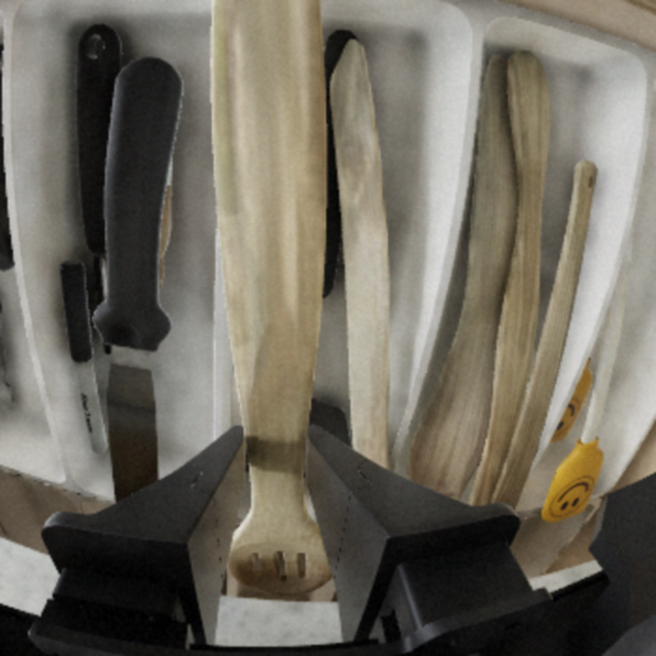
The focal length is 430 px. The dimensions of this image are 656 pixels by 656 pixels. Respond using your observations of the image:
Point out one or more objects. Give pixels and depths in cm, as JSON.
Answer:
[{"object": "black-handled kitchen utensil", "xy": [143, 321], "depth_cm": 18.1}, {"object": "wooden utensil", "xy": [252, 38], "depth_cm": 6.5}, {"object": "wooden spoon", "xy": [525, 274], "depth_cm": 19.5}]

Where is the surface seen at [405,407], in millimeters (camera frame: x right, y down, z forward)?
(38, 39, 208)

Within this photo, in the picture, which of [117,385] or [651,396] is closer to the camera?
[117,385]

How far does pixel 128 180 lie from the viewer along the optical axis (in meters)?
0.153

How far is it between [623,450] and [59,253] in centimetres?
38.5

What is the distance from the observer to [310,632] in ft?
0.505

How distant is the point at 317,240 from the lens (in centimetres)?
9.0

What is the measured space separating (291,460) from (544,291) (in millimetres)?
174

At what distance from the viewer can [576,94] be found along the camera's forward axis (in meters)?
0.177

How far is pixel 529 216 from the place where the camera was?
0.607 ft

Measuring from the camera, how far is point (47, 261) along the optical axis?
0.579ft

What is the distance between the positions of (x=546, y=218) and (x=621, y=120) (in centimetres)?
6.7

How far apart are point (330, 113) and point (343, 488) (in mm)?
140

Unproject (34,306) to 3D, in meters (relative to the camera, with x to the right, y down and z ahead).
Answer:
(-0.137, -0.004, 0.173)

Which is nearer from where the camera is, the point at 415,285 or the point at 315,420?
the point at 415,285

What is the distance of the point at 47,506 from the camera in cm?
32.0

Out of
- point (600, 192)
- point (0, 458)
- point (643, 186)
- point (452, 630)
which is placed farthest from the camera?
point (0, 458)

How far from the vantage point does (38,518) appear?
0.325 meters
